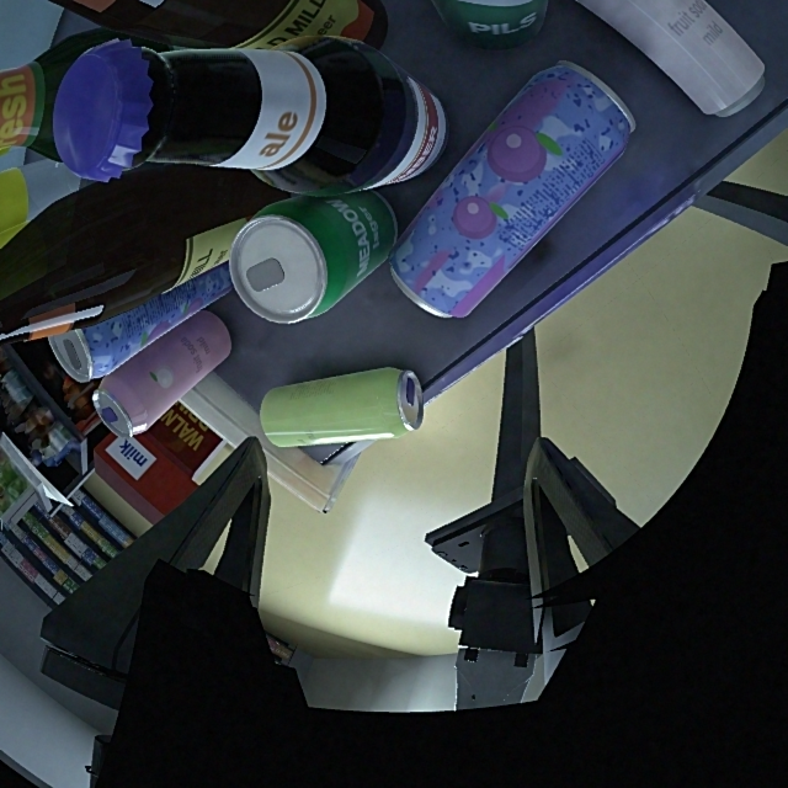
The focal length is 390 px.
[request] Is the gripper lined up with the dark beer bottle located at column 261, row 97 to within 0.04 m?
[reply] no
[request] I need to center on the short green beer can located at column 319, row 246. Shift left or right?
[reply] left
[request] Tell me whether the jaws would still fall short of the tall pink can located at column 696, row 84 once pushed 0.068 m along their axis.
[reply] yes
[request] Does the end effector need a leftward or rightward shift to align with the tall pink can located at column 696, row 84?
[reply] right
[request] How far left/right must the TCP travel to sit in line with the tall light green can located at column 382, row 415? (Unit: meters)
[reply] 0.009 m left
